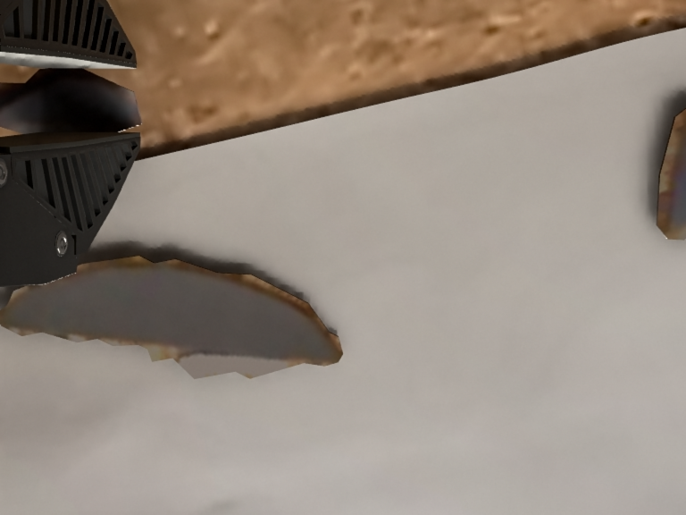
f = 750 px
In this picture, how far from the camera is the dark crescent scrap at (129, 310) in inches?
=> 9.8
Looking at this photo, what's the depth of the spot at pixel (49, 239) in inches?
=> 6.2
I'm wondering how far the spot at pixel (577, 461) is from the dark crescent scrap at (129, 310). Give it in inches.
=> 6.4
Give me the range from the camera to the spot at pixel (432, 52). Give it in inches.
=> 9.3
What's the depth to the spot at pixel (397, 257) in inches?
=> 9.7
